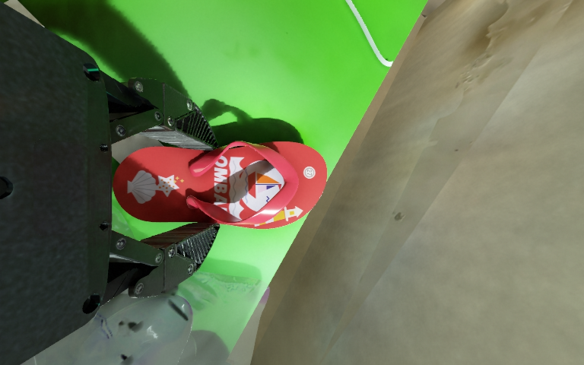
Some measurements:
> What's the span of the red flip flop at pixel (251, 174) along its longest direction (m)? Use a full sentence.
Physically, the red flip flop at pixel (251, 174) is about 0.172 metres in length.
> how wide would u say the red flip flop at pixel (251, 174) is
[m] Use a full sentence.
To fit around the red flip flop at pixel (251, 174), the fingers should spread 0.060 metres.
> What's the depth to the red flip flop at pixel (251, 174) (m)? Use a full sentence.
The camera sees the red flip flop at pixel (251, 174) at a depth of 0.187 metres.
> How far away does the curved white strip at pixel (352, 7) sit from the point where this was shot (m)? Use a full sentence.
In camera coordinates, the curved white strip at pixel (352, 7) has a depth of 0.247 metres.
